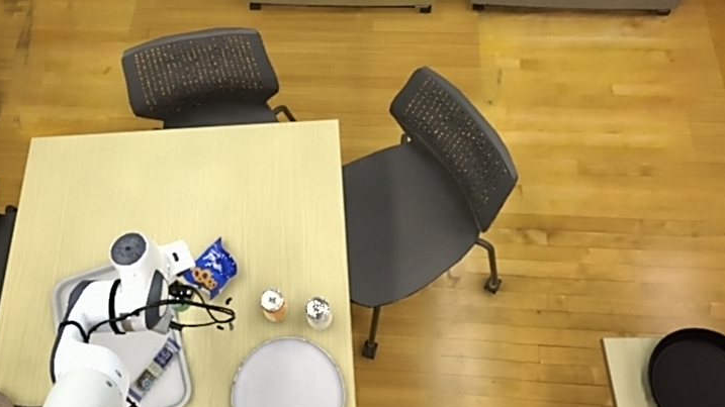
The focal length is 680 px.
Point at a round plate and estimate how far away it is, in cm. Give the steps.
Position in the image: (285, 383)
Edge pixels: (231, 397), (344, 397)
Size in pixels = 344 - 231 = 113 px
Actual size ≈ 26.5 cm
Depth = focal length × actual size / size in pixels = 680 × 26.5 / 113 = 159.5 cm
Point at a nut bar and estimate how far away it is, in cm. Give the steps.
Position in the image: (171, 348)
Edge pixels: (132, 396), (174, 342)
Size in pixels = √((174 - 132)² + (396 - 342)²) = 68 px
Actual size ≈ 15.6 cm
Depth = focal length × actual size / size in pixels = 680 × 15.6 / 68 = 156.0 cm
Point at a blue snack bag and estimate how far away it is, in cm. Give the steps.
Position in the image: (204, 274)
Edge pixels: (197, 287), (230, 254)
Size in pixels = √((230 - 197)² + (287 - 254)²) = 47 px
Actual size ≈ 12.4 cm
Depth = focal length × actual size / size in pixels = 680 × 12.4 / 47 = 179.4 cm
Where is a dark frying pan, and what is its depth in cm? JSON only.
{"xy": [695, 367], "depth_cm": 155.7}
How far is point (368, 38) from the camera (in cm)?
294.2
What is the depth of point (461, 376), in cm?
225.9
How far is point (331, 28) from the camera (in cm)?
298.5
